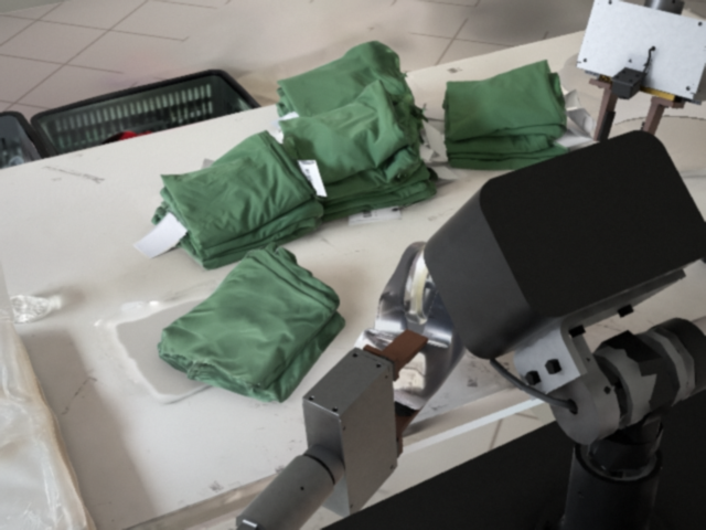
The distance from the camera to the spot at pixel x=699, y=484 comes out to 0.62 m.
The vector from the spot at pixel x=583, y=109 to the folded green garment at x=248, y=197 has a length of 0.54 m.
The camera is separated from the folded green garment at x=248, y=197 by 1.48 m.
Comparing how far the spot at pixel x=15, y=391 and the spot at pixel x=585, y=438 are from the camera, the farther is the spot at pixel x=15, y=391.
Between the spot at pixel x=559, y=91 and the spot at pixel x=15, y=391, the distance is 0.92 m.
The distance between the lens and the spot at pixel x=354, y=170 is 1.52 m.
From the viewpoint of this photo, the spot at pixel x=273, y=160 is 1.50 m away.
